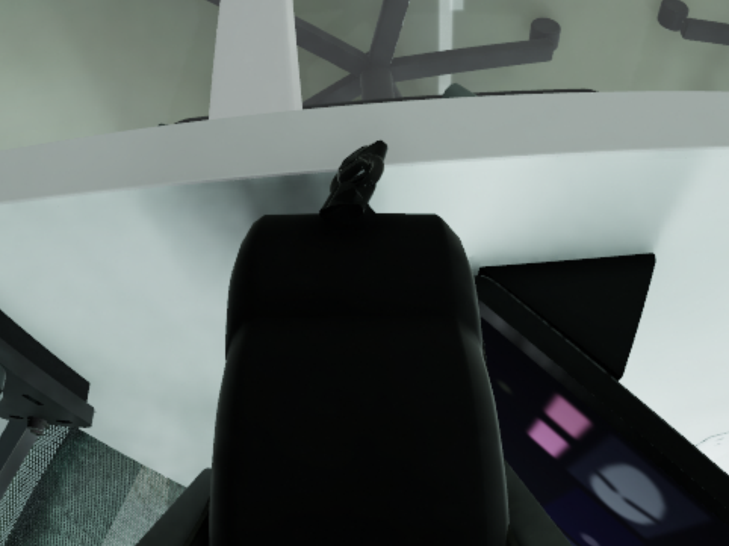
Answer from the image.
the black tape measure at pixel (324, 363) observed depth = 7.6 centimetres
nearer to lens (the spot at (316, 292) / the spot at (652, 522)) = the spot at (316, 292)
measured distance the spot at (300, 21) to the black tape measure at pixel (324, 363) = 80.9 centimetres
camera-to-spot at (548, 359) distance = 16.9 centimetres
